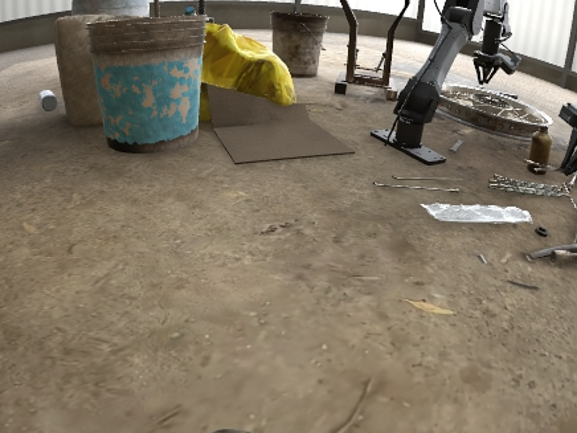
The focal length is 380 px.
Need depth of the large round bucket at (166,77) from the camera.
0.655 m
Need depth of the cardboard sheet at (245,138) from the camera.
0.815 m
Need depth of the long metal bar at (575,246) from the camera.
0.509 m
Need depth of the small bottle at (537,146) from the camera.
0.772 m
